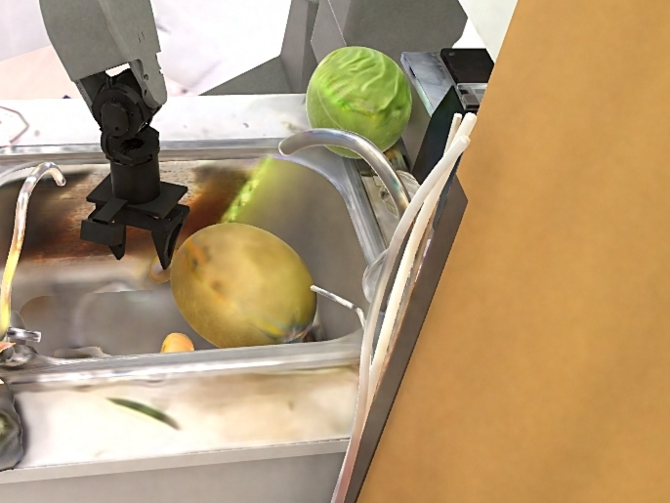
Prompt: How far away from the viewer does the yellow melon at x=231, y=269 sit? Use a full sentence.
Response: The camera's distance to the yellow melon at x=231, y=269 comes out to 5.6 feet.

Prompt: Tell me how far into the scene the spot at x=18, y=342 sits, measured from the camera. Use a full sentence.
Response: In this image, the depth of the spot at x=18, y=342 is roughly 5.6 feet.

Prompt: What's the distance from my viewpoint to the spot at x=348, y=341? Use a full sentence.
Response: Looking through the camera, the spot at x=348, y=341 is about 5.3 feet away.

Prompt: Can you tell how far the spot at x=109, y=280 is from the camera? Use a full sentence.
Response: From the viewpoint of this photo, the spot at x=109, y=280 is 6.1 feet away.

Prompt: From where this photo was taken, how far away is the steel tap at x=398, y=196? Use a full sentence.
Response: In this image, the depth of the steel tap at x=398, y=196 is roughly 4.8 feet.

